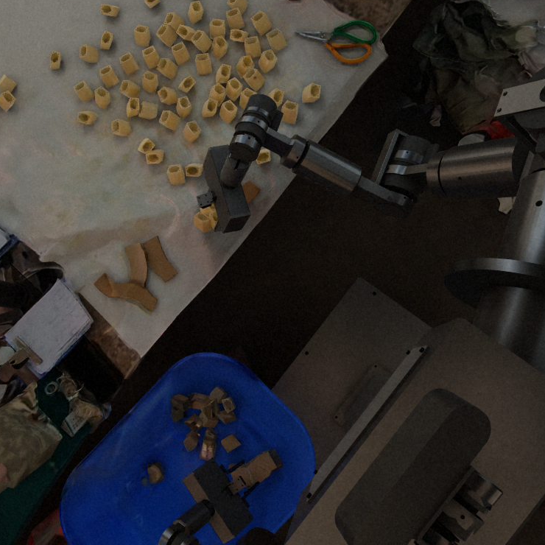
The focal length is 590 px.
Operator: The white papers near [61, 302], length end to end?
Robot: about 23 cm
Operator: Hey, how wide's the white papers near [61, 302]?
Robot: about 15 cm
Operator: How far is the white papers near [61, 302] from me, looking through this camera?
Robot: about 145 cm
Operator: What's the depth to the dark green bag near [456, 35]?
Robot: about 163 cm
